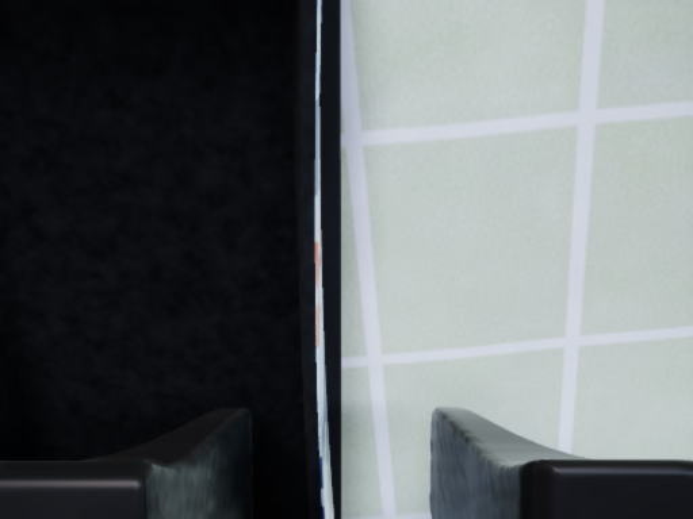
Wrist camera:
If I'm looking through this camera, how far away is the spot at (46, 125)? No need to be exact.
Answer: about 0.13 meters
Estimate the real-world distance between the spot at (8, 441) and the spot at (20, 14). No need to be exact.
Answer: about 0.08 meters
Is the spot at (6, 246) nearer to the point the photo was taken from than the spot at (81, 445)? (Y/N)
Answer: Y
